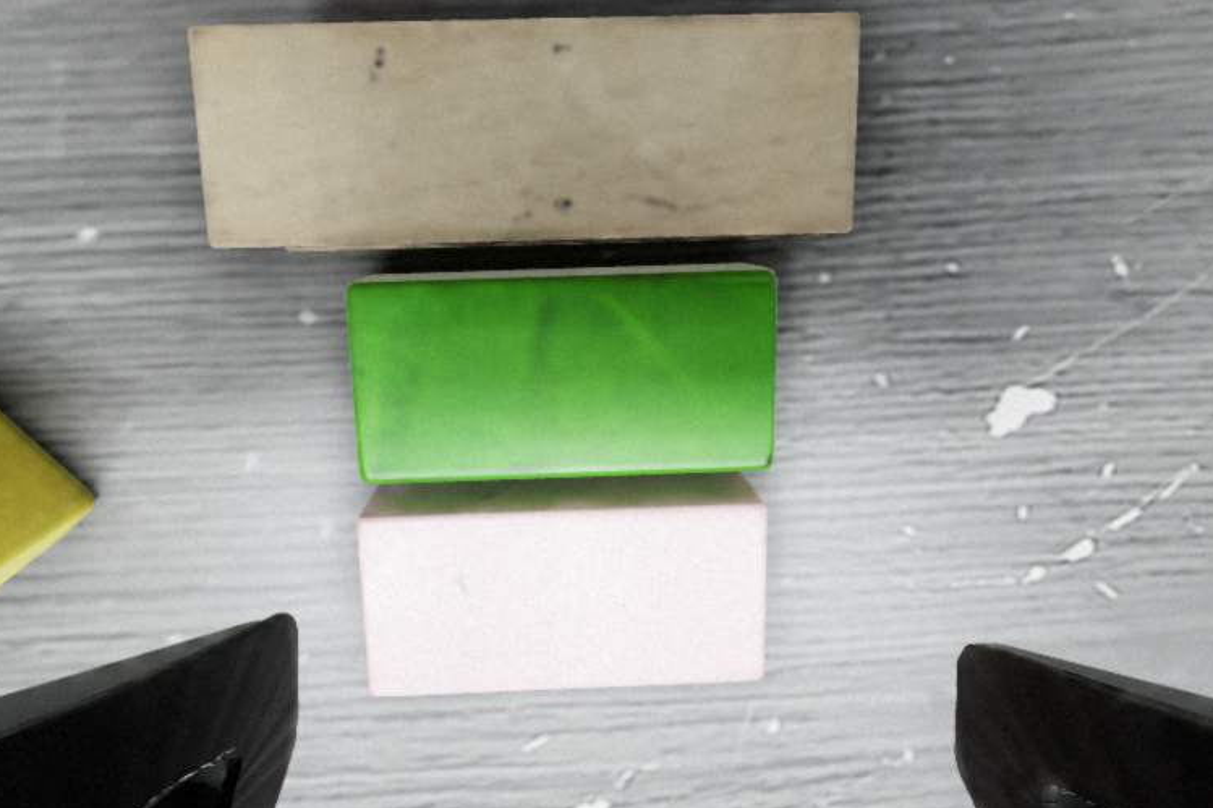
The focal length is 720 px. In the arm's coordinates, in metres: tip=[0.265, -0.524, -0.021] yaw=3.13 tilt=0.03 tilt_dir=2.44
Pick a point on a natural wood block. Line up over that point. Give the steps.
Natural wood block: at (783, 123)
Spot straight below the gripper: (603, 565)
Offset right in the image: about 0.019 m
Offset up in the image: about 0.061 m
Image right, in the arm's axes = (cos(yaw), sin(yaw)) = (cos(3.13), sin(3.13)) = (-1.000, 0.012)
Image up, in the arm's axes = (-sin(yaw), cos(yaw)) = (-0.012, -1.000)
Move = offset right * image right + offset up * image up = 0.019 * (-1.000, 0.012) + 0.061 * (-0.012, -1.000) = (-0.020, -0.061) m
New position = tip + move = (0.265, -0.524) + (-0.020, -0.061) = (0.245, -0.585) m
Distance to move = sqrt((-0.020)^2 + (-0.061)^2) = 0.064 m
Already lined up (within 0.02 m)? 0.064 >= 0.02, so no
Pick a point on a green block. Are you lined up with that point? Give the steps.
Green block: at (668, 342)
Spot straight below the gripper: (603, 565)
Offset right in the image: about 0.009 m
Offset up in the image: about 0.033 m
Image right, in the arm's axes = (cos(yaw), sin(yaw)) = (cos(3.13), sin(3.13)) = (-1.000, 0.012)
Image up, in the arm's axes = (-sin(yaw), cos(yaw)) = (-0.012, -1.000)
Move = offset right * image right + offset up * image up = 0.009 * (-1.000, 0.012) + 0.033 * (-0.012, -1.000) = (-0.009, -0.033) m
New position = tip + move = (0.265, -0.524) + (-0.009, -0.033) = (0.256, -0.557) m
Distance to move = sqrt((-0.009)^2 + (-0.033)^2) = 0.034 m
Lined up (within 0.02 m)? 0.034 >= 0.02, so no
